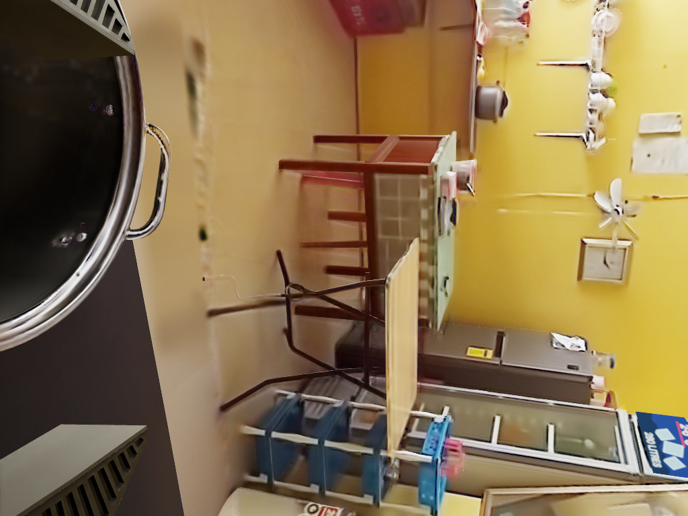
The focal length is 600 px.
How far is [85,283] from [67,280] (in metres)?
0.01

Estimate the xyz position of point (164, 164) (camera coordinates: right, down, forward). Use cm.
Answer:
(-13.8, -7.2, 46.1)

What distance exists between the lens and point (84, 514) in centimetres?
14.5

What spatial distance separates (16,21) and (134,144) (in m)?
0.31

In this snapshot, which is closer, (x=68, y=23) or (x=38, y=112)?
(x=68, y=23)

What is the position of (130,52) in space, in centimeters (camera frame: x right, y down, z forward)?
(-6.1, -5.9, 17.2)

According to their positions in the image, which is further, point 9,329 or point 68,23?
point 9,329

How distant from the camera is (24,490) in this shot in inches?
5.25

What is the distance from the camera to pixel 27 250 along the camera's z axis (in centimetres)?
42.8

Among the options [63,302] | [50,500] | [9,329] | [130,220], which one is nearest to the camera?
[50,500]

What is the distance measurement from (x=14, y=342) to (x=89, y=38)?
0.25 m

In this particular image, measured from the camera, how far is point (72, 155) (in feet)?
1.50

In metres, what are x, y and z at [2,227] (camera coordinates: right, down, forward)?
(-0.255, -0.023, 0.449)

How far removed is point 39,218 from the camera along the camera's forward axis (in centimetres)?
44.6

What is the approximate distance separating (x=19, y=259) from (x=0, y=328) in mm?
94

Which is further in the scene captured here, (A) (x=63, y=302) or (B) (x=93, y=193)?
(B) (x=93, y=193)

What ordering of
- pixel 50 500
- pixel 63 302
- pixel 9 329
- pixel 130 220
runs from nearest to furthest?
1. pixel 50 500
2. pixel 9 329
3. pixel 63 302
4. pixel 130 220

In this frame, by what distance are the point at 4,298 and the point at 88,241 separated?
6.6 centimetres

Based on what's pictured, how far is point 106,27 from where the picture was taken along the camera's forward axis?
159mm

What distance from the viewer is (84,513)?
0.14 metres

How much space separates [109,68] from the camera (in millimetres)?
434

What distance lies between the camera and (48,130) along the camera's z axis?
46.2 cm

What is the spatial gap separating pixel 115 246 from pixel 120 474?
0.29m
